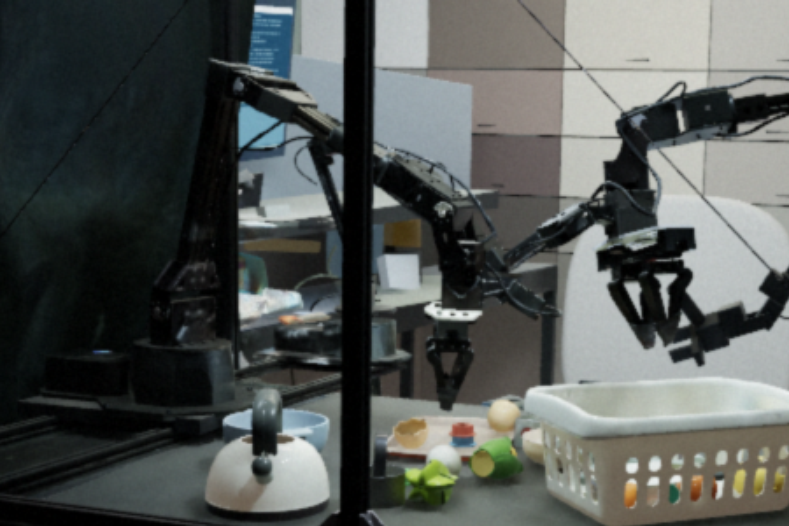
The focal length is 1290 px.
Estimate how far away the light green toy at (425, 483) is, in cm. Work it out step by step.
Real span ≈ 4.6 cm
Edge pixels: (413, 468), (441, 502)
Span in the image = √((441 − 413)² + (502 − 468)²) = 44 px
Depth = focal length × real span / span in the image = 1290 × 4.6 / 44 = 134.9 cm
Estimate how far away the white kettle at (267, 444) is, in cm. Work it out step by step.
Real span ≈ 13.1 cm
Edge pixels: (267, 389), (267, 522)
Span in the image = 522 − 389 = 133 px
Depth = focal length × real span / span in the image = 1290 × 13.1 / 133 = 127.1 cm
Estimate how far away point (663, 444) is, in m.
1.266
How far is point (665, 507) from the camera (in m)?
1.286
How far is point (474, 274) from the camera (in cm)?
150.9
